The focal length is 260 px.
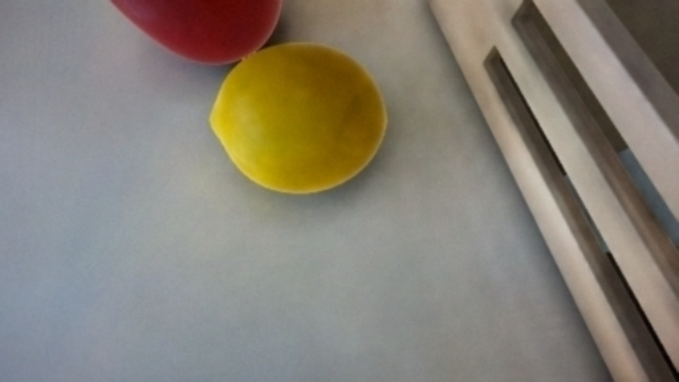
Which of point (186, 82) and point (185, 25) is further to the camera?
point (186, 82)

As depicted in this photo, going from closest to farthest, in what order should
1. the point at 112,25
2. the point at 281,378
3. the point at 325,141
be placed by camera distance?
the point at 325,141, the point at 281,378, the point at 112,25

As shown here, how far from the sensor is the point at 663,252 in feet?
0.237

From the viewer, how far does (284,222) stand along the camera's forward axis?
11.3 cm

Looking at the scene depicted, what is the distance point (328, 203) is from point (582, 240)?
0.097 m

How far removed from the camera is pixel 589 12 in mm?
73

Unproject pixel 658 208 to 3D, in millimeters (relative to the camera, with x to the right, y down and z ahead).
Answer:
(93, 5, 75)

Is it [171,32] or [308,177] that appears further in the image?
[171,32]

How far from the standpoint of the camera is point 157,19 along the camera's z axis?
9.9 centimetres

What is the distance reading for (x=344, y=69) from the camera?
0.250ft

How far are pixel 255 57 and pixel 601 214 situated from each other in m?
0.118

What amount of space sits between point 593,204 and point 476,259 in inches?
1.65

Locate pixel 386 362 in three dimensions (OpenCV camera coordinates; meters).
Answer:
(0.018, 0.064, 0.097)

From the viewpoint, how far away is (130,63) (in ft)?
0.463

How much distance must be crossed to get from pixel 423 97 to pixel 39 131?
0.638ft

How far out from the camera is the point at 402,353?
0.320 feet

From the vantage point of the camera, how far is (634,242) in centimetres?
7.5
